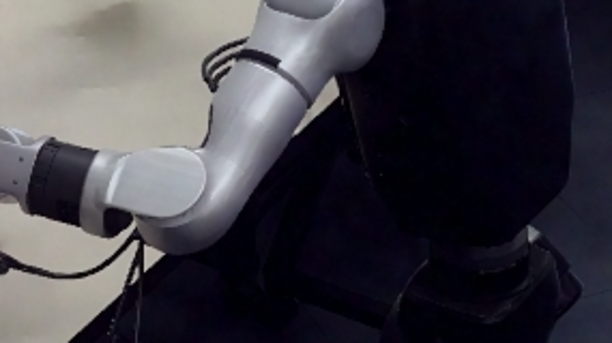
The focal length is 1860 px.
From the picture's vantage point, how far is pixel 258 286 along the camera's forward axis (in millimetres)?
2779

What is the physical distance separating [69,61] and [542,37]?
55.7 centimetres

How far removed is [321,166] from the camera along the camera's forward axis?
101.00 inches

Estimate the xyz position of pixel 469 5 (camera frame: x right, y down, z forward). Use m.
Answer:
(0.126, -0.129, 1.443)

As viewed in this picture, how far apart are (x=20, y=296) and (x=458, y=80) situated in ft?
1.36

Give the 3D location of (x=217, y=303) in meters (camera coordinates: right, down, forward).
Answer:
(-0.134, 0.200, 2.821)

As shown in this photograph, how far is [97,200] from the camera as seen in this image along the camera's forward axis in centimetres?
133.5

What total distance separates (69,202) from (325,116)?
51.1 cm

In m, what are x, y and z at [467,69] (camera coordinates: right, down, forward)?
(0.125, -0.080, 1.456)

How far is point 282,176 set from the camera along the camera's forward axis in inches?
111.90

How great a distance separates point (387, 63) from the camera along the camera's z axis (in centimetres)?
146.9

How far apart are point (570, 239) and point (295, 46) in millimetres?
1655

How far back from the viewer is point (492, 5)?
1.47m

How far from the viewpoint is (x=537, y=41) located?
153.2 cm

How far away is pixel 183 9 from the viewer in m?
1.97

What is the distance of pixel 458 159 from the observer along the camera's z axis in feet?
4.87
